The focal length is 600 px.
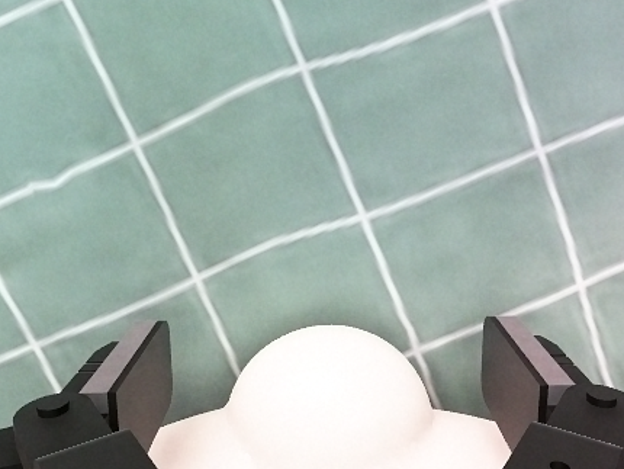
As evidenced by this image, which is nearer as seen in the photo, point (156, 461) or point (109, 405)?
point (109, 405)

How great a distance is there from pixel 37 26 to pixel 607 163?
0.473ft

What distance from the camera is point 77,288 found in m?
0.16

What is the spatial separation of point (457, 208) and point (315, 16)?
0.195 feet

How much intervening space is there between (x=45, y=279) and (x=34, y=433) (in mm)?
70

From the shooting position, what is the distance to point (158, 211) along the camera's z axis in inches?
6.08

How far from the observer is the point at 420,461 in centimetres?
14.2

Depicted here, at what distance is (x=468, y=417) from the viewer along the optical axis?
6.39 inches

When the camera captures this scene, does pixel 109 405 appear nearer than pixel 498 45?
Yes

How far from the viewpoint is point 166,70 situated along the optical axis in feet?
0.48

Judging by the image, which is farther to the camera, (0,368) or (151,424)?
(0,368)

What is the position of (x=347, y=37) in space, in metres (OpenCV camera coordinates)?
(0.009, -0.048, 0.143)

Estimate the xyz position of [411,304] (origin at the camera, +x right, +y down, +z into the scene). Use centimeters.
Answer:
(2.6, 1.8, 15.9)

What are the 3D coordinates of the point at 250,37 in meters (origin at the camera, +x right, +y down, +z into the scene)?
(-0.015, -0.048, 0.143)

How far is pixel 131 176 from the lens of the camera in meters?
0.15

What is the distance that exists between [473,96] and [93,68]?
3.67 inches

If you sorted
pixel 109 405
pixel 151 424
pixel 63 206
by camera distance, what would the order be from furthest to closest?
pixel 63 206 > pixel 151 424 > pixel 109 405

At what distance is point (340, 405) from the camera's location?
14.0 cm

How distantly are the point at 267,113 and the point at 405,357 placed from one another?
7.4 centimetres

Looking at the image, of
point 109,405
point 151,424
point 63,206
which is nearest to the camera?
point 109,405

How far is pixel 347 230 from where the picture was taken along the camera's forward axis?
15.4 cm

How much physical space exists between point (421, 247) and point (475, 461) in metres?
0.05

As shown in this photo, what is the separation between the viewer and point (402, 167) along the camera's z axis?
15.0 cm
